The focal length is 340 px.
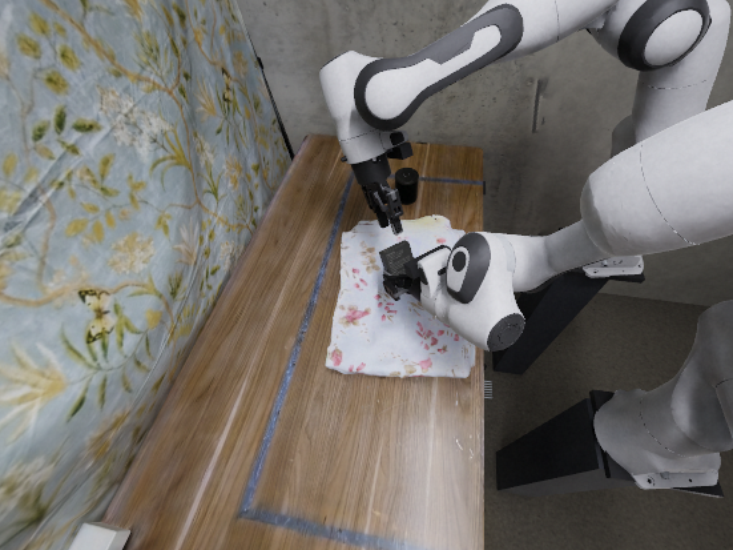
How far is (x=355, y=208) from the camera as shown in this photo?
3.764ft

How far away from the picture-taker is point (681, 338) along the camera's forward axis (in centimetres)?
167.3

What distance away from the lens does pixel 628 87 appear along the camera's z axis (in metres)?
1.009

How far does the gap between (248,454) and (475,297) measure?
0.597 m

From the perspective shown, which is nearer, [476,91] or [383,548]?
[383,548]

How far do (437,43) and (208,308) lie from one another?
809 mm

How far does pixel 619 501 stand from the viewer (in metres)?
1.335

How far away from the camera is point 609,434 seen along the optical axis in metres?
0.663

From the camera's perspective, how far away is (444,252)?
0.588 m

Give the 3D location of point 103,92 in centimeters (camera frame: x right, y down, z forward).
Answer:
(-44.3, -31.0, 58.3)

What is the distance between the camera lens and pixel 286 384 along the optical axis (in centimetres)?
82.7

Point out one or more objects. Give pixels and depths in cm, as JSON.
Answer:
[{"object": "black speaker", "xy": [402, 176], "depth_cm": 107.3}]

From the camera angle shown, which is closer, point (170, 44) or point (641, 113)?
point (641, 113)

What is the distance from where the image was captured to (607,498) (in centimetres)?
134.3

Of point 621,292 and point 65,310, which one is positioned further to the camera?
point 621,292

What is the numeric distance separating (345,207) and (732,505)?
192.1 cm

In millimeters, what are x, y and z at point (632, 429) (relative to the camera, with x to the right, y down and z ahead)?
(495, 285, 606)

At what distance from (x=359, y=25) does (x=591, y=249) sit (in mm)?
1038
